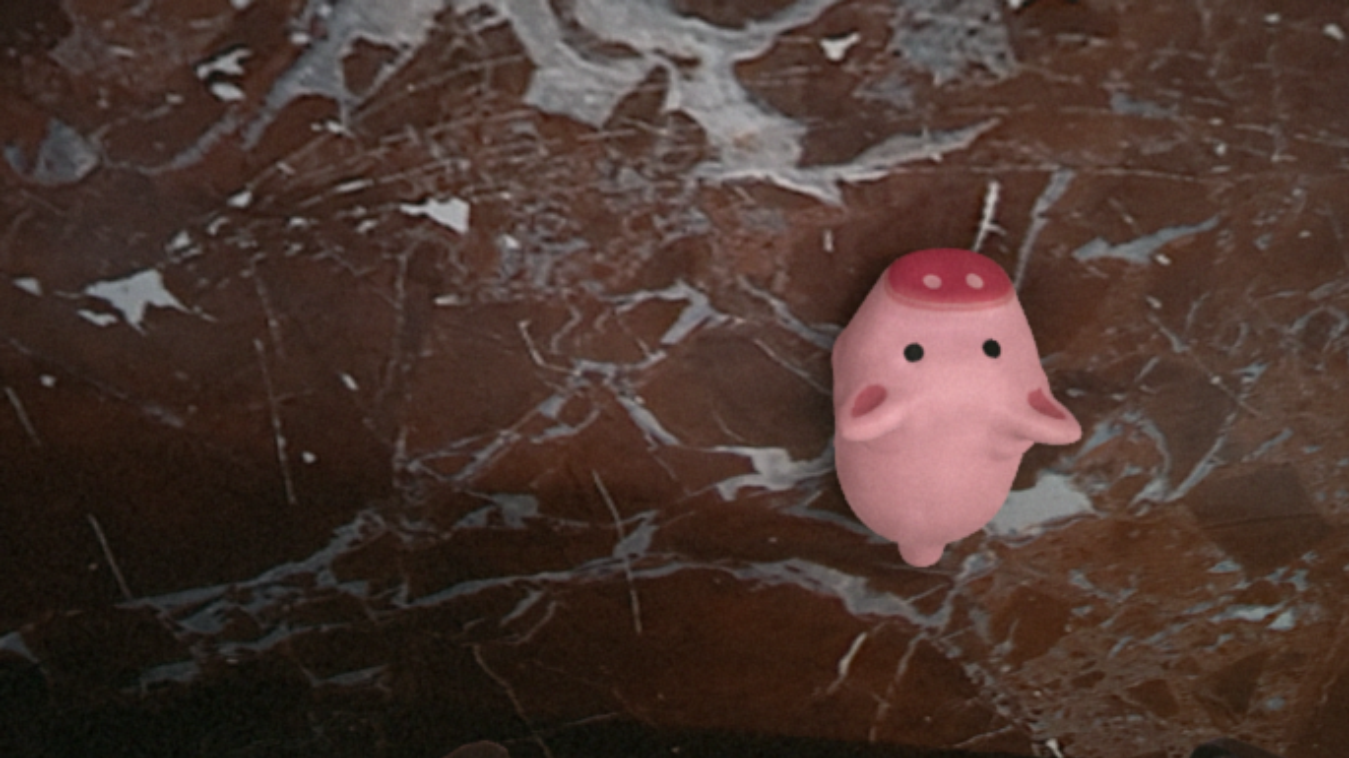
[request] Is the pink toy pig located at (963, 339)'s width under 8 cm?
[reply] yes
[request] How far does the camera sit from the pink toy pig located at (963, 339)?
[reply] 7 in
